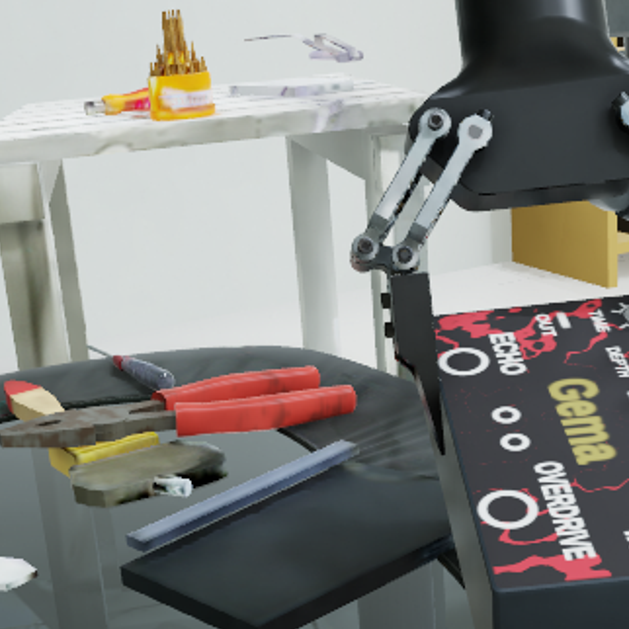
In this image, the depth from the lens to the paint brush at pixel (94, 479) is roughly 0.574 m.
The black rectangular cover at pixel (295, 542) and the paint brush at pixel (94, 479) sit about 0.135 m from each other.
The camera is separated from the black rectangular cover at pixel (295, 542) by 0.485 m.
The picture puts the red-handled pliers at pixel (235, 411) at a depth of 0.624 m.
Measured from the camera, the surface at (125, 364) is 0.764 m away.
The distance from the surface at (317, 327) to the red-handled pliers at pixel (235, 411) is 0.801 m.
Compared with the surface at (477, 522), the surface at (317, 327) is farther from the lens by 1.094 m.
